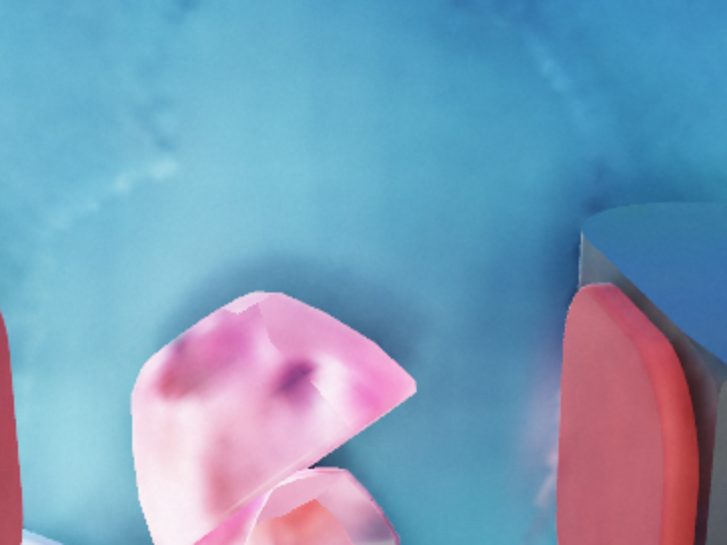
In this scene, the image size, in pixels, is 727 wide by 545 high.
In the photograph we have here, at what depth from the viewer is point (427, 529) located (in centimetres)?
17.4

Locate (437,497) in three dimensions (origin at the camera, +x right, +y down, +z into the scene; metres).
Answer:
(0.011, 0.032, 0.172)

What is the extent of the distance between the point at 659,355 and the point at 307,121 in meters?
0.074

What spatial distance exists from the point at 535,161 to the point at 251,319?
4.3 cm

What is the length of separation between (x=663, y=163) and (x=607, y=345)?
62mm

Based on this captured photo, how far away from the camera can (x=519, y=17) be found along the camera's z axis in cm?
15.2

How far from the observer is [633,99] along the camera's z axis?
6.15 inches

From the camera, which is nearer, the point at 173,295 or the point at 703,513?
the point at 703,513

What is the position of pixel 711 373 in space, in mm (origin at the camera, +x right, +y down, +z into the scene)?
(25, 7, 88)

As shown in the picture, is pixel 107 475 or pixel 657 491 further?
pixel 107 475

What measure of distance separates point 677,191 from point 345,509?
0.063m

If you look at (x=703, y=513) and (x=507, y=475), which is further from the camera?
(x=507, y=475)

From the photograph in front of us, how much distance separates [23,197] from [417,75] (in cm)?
5.5

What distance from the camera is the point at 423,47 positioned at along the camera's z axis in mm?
153

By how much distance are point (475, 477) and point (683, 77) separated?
0.205 feet

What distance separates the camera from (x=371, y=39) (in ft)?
0.501

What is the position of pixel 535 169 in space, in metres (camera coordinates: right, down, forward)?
(0.023, -0.014, 0.158)

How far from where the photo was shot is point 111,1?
0.493 feet

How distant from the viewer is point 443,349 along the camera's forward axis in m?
0.166

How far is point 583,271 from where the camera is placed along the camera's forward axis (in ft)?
0.387

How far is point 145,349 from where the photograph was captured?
16.4cm
